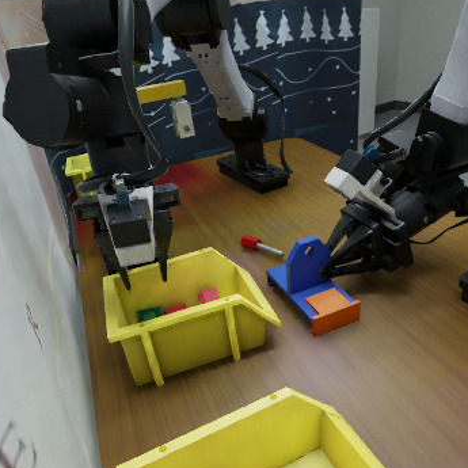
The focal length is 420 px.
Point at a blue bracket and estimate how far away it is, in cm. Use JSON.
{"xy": [315, 293], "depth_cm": 50.8}
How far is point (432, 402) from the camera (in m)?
0.39
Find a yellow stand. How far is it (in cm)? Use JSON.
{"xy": [174, 90], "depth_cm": 59.1}
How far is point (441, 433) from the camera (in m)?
0.36
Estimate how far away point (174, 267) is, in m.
0.50
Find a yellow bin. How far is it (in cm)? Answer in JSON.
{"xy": [204, 328], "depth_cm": 43.6}
